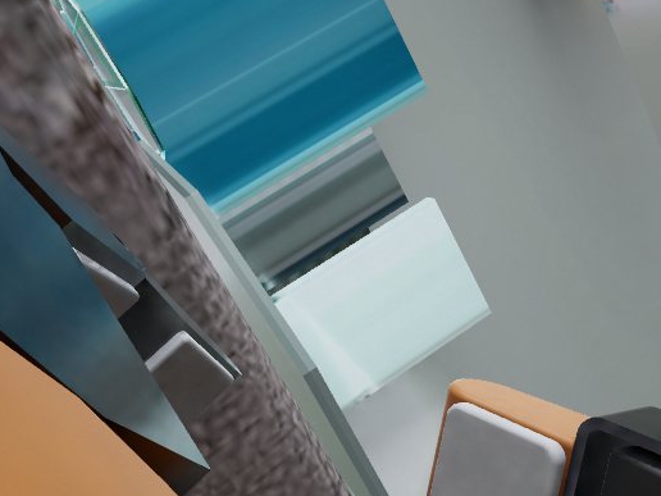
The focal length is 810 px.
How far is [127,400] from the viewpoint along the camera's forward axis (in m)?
0.037

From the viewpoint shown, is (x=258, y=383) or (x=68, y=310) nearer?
(x=68, y=310)

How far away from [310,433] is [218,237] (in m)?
0.069

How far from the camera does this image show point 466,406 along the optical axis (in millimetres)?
149

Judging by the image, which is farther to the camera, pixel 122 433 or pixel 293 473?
pixel 293 473

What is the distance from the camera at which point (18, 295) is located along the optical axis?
1.35 inches

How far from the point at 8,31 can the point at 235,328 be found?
0.280 ft

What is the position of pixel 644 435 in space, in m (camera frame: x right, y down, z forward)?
(0.049, 0.029, 0.127)

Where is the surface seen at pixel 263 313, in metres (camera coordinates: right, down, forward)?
(-0.014, 0.014, 0.170)

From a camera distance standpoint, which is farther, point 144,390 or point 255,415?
point 255,415

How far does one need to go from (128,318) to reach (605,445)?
8.4 cm

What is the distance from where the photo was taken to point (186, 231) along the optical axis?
0.199 m

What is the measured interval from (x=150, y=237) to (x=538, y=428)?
0.324ft

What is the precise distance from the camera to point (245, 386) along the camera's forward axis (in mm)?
204

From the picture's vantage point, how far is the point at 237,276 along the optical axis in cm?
17.4

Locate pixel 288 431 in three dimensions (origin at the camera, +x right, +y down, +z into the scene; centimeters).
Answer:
(-1.1, 4.8, 21.1)

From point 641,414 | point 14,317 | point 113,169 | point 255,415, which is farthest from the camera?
point 255,415

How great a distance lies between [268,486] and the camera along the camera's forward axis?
20.9cm

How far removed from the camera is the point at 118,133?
0.188 meters

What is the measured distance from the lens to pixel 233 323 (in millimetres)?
203

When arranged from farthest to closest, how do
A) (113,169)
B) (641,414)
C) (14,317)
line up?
(113,169)
(641,414)
(14,317)

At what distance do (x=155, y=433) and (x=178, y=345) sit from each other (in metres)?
0.105
